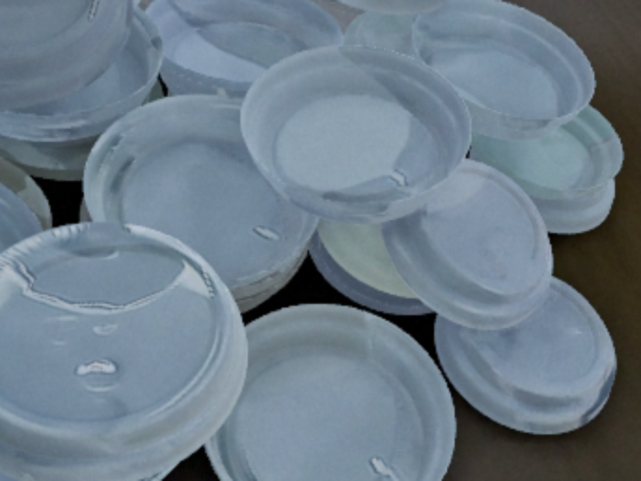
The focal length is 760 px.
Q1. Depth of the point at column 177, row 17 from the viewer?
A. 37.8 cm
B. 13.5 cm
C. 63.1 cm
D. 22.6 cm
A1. A

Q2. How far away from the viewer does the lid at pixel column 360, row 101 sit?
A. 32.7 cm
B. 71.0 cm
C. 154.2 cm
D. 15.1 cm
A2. A

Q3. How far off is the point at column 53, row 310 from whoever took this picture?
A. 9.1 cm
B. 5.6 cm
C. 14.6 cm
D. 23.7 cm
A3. D

